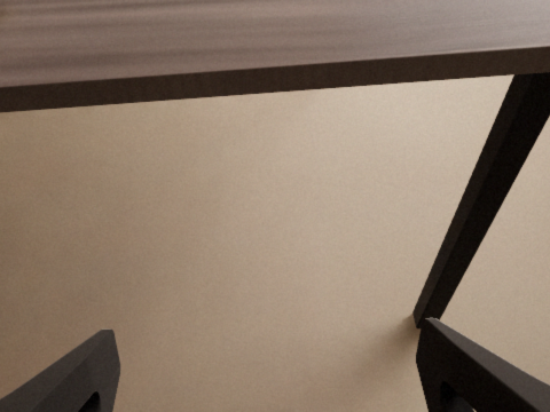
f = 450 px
(1) Say the depth of the surface at column 511, row 411. Use a full sentence.
Solution: From where the picture was taken, the surface at column 511, row 411 is about 7.4 centimeters away.
(2) depth check: the surface at column 448, row 405 beyond the surface at column 543, row 405?
Solution: yes
(3) What's the depth to the surface at column 17, row 403? Use a full sentence.
Solution: The image puts the surface at column 17, row 403 at a depth of 7.4 centimeters.
(4) The surface at column 36, row 389 is how far from the camera? Use a full sentence.
Solution: From the lens, the surface at column 36, row 389 is about 7.9 centimeters away.
(5) Between the surface at column 511, row 411 and the surface at column 17, row 403, what's the distance? Use a full sentence.
Solution: The actual distance between the surface at column 511, row 411 and the surface at column 17, row 403 is close to 8.2 centimeters.
